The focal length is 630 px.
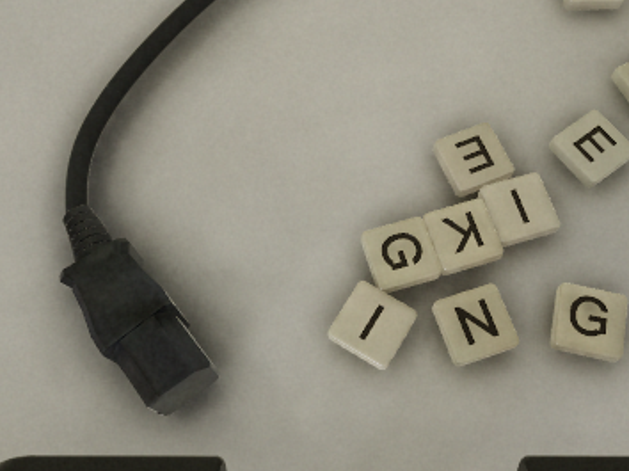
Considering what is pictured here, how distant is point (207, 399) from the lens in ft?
0.56

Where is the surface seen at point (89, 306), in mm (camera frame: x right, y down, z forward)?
(-57, 18, 162)

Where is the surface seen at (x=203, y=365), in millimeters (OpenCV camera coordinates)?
(-27, 32, 155)

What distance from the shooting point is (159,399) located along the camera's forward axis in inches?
5.97

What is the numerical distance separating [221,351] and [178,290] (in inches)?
0.87

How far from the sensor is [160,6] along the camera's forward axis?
0.22 metres

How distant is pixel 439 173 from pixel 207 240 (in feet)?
0.24

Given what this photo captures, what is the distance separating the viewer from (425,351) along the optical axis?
0.569 ft

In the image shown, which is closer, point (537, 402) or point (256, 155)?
point (537, 402)

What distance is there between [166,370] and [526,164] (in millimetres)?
122

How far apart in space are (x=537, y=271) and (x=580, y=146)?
0.135 ft

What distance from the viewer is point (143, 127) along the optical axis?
0.20 m

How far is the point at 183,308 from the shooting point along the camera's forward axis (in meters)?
0.18

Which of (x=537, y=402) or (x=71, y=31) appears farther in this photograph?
(x=71, y=31)

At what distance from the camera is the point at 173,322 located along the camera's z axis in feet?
0.53

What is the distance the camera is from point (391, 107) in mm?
203

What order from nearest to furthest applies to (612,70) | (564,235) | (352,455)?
1. (352,455)
2. (564,235)
3. (612,70)
